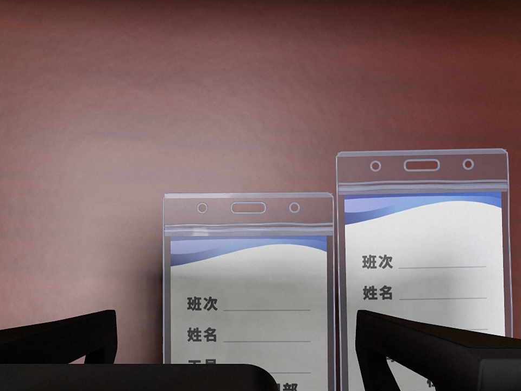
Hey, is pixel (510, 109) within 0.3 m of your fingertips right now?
yep
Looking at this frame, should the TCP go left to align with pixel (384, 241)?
nope
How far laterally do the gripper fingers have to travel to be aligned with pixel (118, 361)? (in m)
left 0.049 m
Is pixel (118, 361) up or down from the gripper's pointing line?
down
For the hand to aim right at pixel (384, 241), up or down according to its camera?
up
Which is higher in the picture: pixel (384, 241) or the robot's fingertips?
pixel (384, 241)
